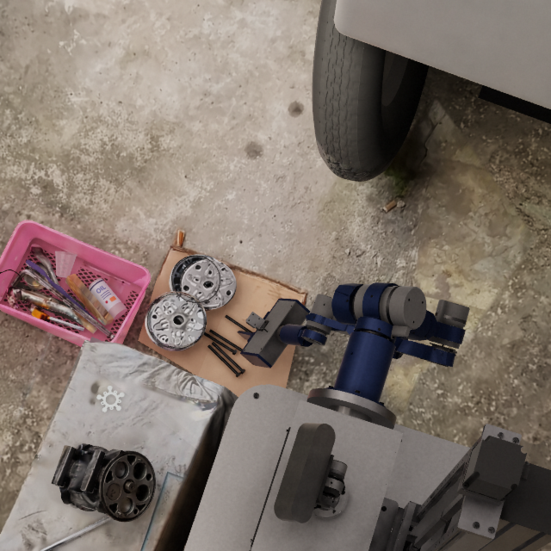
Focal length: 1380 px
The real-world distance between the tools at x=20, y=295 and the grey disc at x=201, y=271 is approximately 0.41 m.
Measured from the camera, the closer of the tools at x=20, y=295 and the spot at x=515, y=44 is the spot at x=515, y=44.
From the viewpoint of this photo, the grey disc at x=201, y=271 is 3.12 m away.
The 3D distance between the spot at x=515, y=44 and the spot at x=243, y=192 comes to 0.99 m.
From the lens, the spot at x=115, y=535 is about 2.74 m away.
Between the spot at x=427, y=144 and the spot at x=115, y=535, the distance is 1.21 m.
